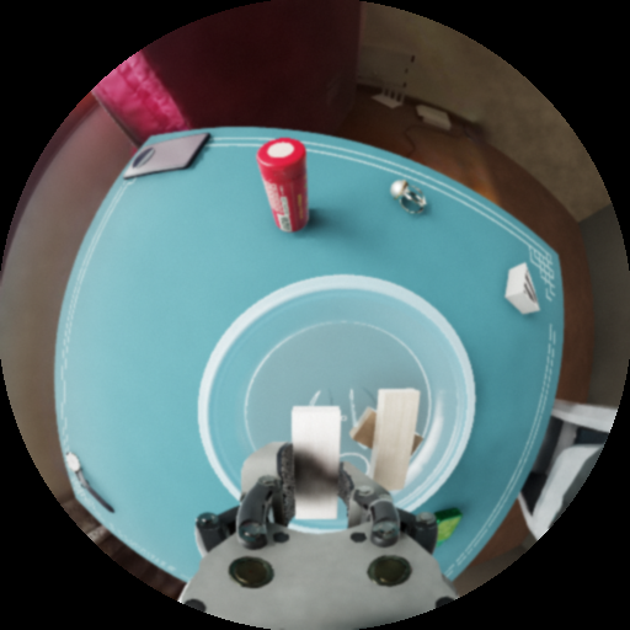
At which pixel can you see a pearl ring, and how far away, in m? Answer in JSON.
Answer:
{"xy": [398, 195], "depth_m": 0.191}

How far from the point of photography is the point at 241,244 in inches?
7.75

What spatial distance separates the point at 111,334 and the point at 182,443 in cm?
15.5

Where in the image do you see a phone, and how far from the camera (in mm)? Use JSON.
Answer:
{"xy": [144, 165], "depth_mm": 212}

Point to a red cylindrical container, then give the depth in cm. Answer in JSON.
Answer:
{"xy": [275, 155], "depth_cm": 11.1}

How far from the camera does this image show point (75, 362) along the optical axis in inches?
6.94

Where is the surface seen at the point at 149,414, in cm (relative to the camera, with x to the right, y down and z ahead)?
(-17.7, 10.6, 17.0)

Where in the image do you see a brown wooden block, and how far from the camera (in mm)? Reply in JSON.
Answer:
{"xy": [359, 436], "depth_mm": 155}

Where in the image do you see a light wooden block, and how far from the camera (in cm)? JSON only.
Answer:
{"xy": [385, 463], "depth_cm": 13.7}

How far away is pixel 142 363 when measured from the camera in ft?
0.583

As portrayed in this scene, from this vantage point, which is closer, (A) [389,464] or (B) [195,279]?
(A) [389,464]

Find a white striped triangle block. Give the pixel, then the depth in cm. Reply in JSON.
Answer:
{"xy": [517, 277], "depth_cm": 17.7}

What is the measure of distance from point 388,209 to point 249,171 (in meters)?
0.166

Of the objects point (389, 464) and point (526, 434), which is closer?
point (389, 464)

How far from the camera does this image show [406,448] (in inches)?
5.48

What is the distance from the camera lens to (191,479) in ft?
0.527

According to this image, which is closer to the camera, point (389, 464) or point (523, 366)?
point (389, 464)

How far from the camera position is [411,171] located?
0.217 meters

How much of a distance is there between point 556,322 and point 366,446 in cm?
34.9

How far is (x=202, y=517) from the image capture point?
5.2 cm

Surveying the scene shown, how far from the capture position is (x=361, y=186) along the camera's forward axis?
0.686ft

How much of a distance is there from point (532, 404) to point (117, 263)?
0.582m

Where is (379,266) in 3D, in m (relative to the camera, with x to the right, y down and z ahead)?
(0.060, -0.045, 0.195)
